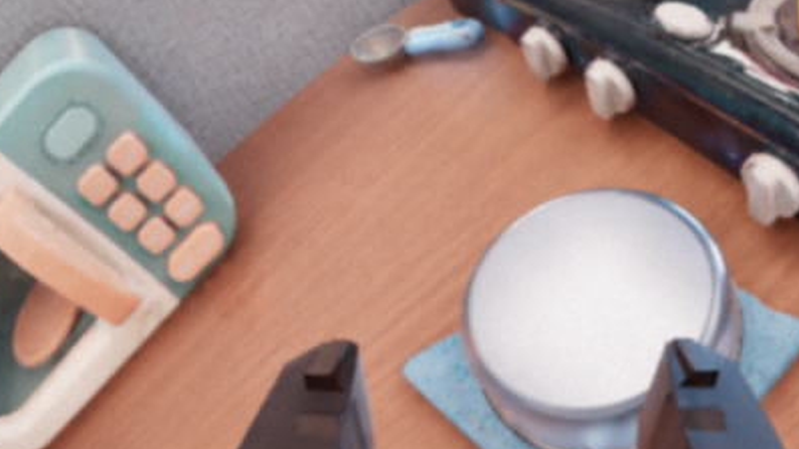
* **measured depth of the silver metal pot @ (544, 357):** 19.7 centimeters
* **fingertip approach distance the blue folded cloth @ (445, 377):** 9.2 centimeters
* **the silver metal pot @ (544, 357) left-right relation to gripper:** right
